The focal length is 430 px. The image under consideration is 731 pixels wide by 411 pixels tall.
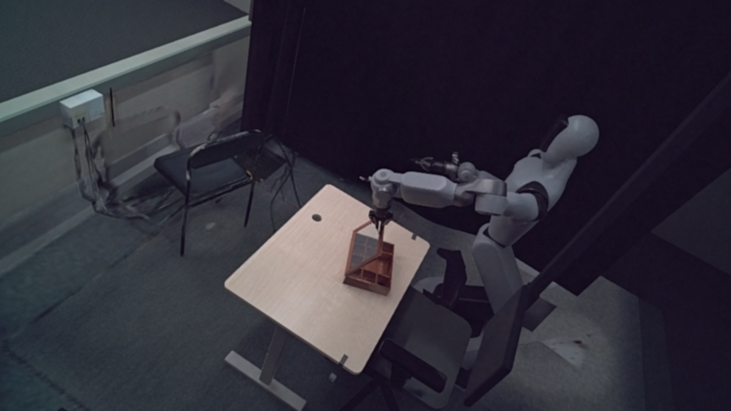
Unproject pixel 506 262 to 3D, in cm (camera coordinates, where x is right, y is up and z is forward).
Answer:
(65.2, -26.6, 200.8)

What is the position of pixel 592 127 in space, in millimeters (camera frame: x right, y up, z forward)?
(826, 284, 1576)

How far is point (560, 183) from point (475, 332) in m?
0.992

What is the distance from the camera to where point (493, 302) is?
212.6cm

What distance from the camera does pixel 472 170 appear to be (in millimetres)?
2170

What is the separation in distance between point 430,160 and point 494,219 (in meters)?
0.525

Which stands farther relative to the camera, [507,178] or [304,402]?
[304,402]

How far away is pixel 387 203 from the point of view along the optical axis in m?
1.544

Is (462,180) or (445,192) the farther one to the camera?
(462,180)

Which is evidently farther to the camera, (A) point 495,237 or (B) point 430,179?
(A) point 495,237

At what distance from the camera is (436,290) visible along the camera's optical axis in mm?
2367

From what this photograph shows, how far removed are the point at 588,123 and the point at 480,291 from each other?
1.030 m

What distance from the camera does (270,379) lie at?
78.80 inches

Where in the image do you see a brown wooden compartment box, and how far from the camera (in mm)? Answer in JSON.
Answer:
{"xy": [377, 277], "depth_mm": 1797}

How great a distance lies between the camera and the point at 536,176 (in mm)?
1718

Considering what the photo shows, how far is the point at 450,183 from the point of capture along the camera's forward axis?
140.7cm

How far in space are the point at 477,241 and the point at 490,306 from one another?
1.302 ft

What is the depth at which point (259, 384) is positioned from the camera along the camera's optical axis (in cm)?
204.4
